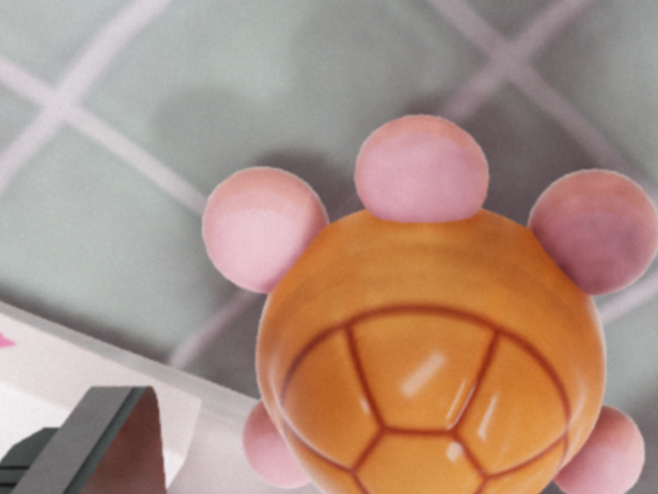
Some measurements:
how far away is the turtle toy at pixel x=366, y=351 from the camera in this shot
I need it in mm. 150
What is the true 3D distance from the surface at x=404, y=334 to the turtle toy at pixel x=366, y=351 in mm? 5
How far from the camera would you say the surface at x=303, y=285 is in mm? 158
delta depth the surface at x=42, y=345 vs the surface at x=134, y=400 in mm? 45
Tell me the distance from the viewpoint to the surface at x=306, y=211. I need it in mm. 159
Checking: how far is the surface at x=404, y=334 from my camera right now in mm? 148
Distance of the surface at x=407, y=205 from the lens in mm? 151
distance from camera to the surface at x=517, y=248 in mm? 153
